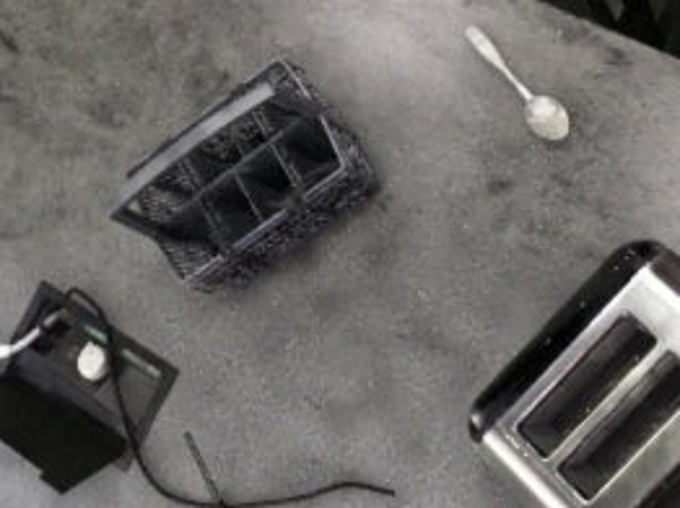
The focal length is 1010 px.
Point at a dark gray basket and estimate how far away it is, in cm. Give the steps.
Pixel: (273, 172)
Opposite edges: (160, 251), (339, 114)
Apparent size = sqrt((339 - 160)^2 + (251 - 114)^2) = 225 px
Physical size ≈ 24.0 cm
Distance from the camera = focal length * physical size / apparent size = 1010 * 24.0 / 225 = 107.7 cm
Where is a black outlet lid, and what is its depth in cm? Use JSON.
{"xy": [53, 444], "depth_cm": 116.1}
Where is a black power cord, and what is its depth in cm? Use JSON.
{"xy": [48, 335], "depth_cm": 123.6}
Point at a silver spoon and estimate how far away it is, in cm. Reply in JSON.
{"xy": [546, 123], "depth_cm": 106.9}
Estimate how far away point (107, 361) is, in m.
1.22
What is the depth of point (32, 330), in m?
1.26
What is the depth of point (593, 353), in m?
0.86
